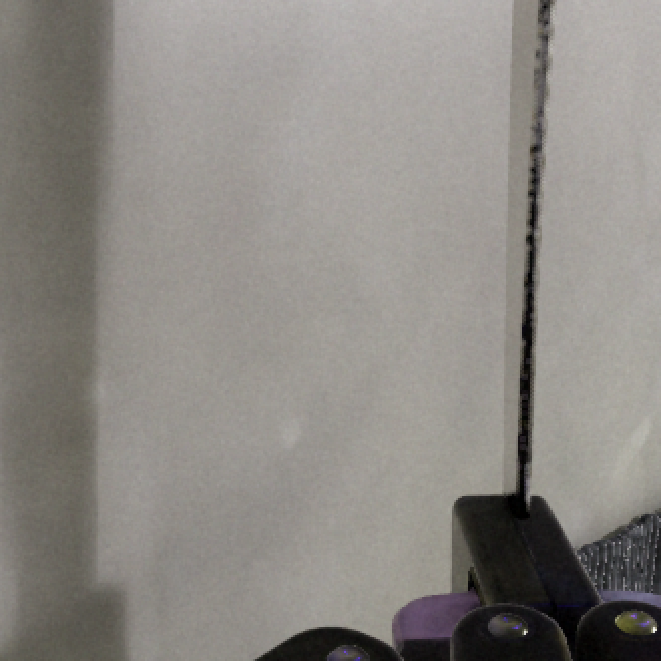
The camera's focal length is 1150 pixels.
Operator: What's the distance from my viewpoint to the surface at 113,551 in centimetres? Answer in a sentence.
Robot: Its depth is about 16.0 cm.
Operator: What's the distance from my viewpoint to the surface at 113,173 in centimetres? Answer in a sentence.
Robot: Its depth is about 14.9 cm.
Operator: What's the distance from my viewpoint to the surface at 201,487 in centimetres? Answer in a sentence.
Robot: Its depth is about 17.2 cm.
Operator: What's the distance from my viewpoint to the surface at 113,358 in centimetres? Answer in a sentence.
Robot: Its depth is about 15.4 cm.
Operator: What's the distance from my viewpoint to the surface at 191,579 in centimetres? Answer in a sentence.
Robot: Its depth is about 17.4 cm.
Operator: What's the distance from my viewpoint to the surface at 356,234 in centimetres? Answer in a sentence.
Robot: Its depth is about 19.1 cm.
